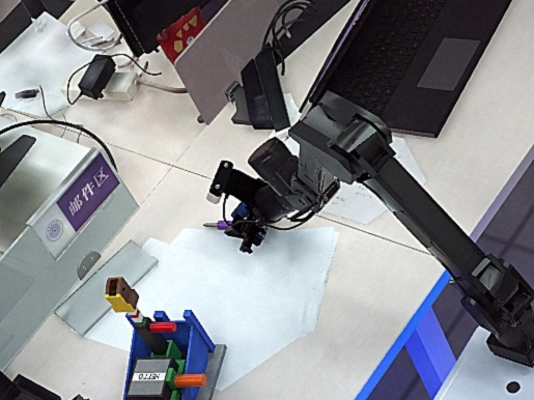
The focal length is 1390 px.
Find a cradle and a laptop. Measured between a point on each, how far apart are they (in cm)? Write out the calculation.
Cradle: pixel (170, 374), depth ≈ 204.4 cm
Laptop: pixel (408, 40), depth ≈ 245.3 cm
Difference in the image plane ≈ 67.1 cm
Depth difference = 245.3 - 204.4 = 40.9 cm
Distance = √(difference in the image plane² + depth difference²) = √(67.1² + 40.9²) = 78.6 cm
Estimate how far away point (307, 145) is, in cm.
188.0
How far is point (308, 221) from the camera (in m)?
2.274
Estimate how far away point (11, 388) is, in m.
2.278
